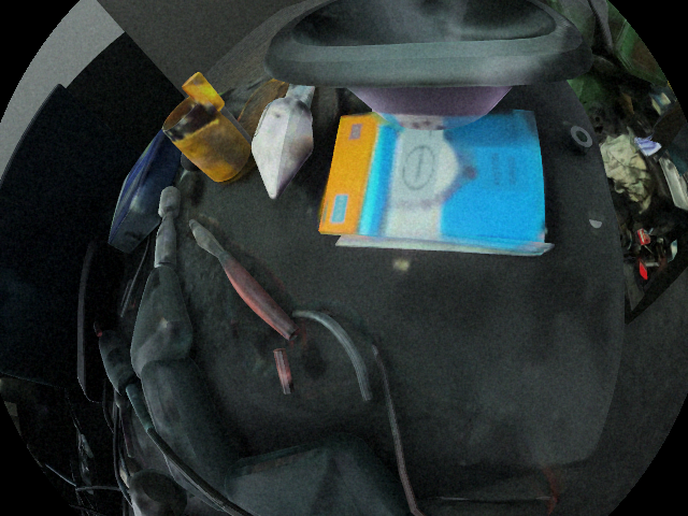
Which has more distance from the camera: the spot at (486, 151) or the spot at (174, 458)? The spot at (486, 151)
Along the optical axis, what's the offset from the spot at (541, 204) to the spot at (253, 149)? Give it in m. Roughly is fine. 0.07m
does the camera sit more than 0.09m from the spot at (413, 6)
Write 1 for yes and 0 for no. 1
